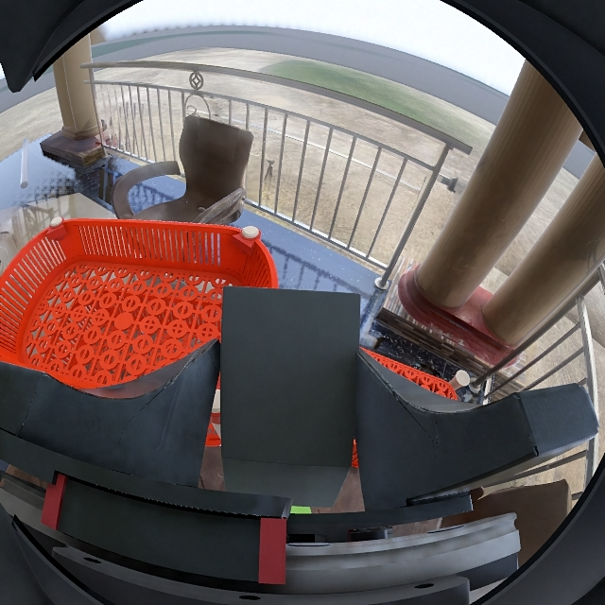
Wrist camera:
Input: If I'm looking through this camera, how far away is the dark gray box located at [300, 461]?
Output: 122 mm.
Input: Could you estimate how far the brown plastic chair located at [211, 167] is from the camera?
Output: 1177 mm.
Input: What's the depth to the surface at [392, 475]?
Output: 80 mm.
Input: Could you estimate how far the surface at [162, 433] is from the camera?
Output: 79 mm.
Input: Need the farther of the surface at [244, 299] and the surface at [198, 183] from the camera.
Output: The surface at [198, 183].
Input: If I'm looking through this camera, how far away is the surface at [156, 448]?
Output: 74 mm.
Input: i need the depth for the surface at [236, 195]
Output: 1028 mm.
